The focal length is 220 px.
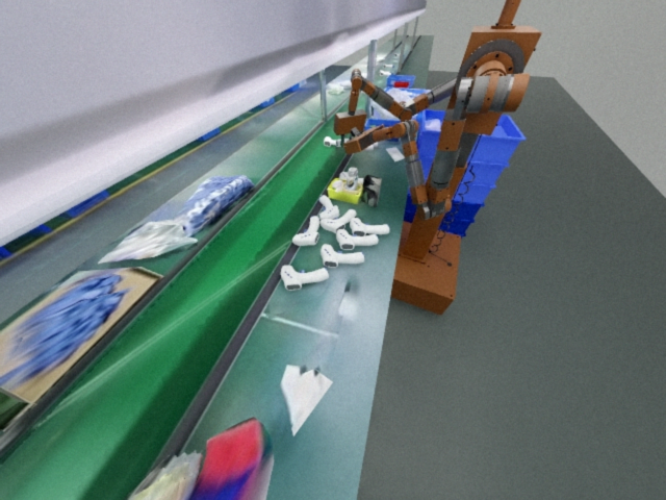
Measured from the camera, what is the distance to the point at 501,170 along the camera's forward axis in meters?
1.311

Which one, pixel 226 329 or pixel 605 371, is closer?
pixel 226 329

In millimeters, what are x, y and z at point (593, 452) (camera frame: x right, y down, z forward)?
(1190, 924, 982)

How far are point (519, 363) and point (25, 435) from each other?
1.917 metres

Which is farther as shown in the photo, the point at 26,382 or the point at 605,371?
the point at 605,371

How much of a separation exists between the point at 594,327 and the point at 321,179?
1930 mm

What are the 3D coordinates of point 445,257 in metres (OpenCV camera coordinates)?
(0.746, 0.052, 1.422)

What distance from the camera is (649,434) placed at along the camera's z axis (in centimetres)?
101.8

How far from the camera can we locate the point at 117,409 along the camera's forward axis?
50.0cm

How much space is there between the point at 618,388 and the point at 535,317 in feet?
1.443

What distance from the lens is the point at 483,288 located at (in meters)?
1.560

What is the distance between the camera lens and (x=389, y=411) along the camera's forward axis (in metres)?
1.095

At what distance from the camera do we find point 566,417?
1.067m

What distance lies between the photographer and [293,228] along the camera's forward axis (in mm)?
900

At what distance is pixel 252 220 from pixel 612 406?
2.002 metres

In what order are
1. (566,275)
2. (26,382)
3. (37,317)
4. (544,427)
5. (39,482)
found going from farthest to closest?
(566,275) → (544,427) → (37,317) → (26,382) → (39,482)

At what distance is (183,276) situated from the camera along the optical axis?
748 millimetres
